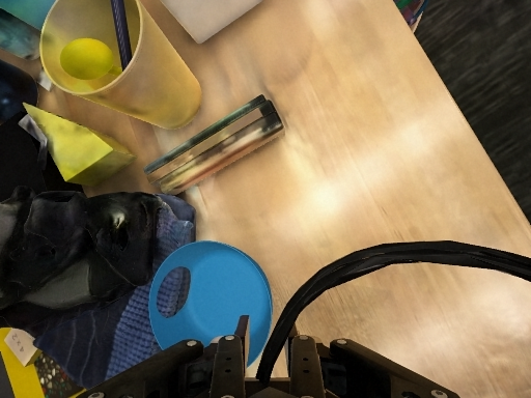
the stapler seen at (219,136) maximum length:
156 mm.
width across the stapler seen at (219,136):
43 mm.
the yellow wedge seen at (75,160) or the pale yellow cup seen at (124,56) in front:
The pale yellow cup.
